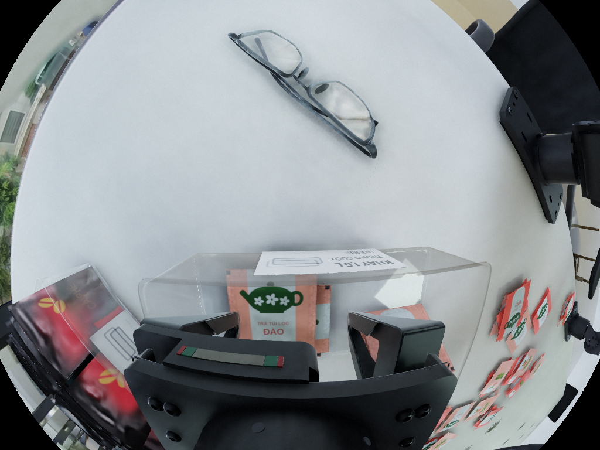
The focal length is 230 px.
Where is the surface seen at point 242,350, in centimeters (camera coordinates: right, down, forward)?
(-1.8, 3.9, 6.2)

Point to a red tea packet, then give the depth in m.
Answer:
(513, 300), 0.187 m

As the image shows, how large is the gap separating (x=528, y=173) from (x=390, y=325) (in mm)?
296

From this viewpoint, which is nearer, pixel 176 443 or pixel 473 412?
pixel 176 443

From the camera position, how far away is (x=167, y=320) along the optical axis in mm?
78

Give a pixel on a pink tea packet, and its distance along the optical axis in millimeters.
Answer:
[475, 412], 237 millimeters

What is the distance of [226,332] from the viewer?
132 millimetres

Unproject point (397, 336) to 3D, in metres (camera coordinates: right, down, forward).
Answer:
(0.037, 0.043, 0.074)

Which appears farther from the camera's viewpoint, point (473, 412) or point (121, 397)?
point (473, 412)

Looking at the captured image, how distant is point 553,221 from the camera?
0.179m

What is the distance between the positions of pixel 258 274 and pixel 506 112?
0.290 m

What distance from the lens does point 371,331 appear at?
0.315ft

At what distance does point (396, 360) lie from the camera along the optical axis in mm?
71

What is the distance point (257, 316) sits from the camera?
0.156 m

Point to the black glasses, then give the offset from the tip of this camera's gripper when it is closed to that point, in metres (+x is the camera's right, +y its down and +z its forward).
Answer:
(329, 95), offset (0.024, -0.159, -0.005)

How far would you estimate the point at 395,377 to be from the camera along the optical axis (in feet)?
0.159

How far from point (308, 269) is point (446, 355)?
0.140 m

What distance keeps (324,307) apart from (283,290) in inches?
1.44

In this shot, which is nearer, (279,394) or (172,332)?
(279,394)

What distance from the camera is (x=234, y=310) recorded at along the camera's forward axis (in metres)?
0.156
